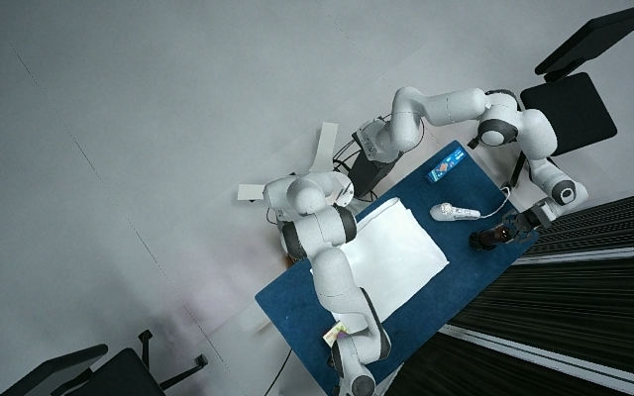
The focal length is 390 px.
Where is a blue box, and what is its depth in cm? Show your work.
Location: (438, 171)
Endpoints: (429, 180), (463, 150)
Size in the image = sqrt((463 - 429)^2 + (180 - 150)^2) = 45 px
Real size ≈ 21.9 cm
Distance from the camera = focal length * real size / size in the image = 390 * 21.9 / 45 = 189.8 cm
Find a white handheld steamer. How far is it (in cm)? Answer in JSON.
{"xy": [474, 214], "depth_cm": 169.8}
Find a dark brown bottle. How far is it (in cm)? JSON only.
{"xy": [497, 235], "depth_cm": 153.7}
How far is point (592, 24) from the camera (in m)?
1.714
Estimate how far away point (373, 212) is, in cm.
175.8
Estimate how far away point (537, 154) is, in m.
1.311
